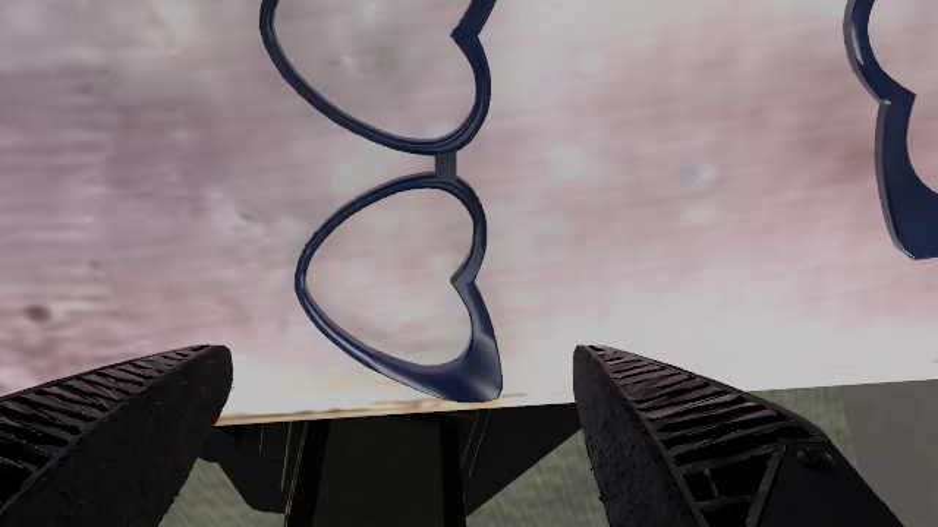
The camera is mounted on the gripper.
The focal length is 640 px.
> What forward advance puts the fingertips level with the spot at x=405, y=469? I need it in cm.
33.6
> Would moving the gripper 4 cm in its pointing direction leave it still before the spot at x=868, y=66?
No
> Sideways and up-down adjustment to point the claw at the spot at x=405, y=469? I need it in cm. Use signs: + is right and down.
[-4.1, +29.0]
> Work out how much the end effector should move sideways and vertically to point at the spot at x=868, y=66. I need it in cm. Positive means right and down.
[+10.5, -6.1]
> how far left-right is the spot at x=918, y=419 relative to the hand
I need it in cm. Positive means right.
+30.3
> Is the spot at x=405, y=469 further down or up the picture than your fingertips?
Down
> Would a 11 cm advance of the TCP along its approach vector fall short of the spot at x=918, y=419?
Yes
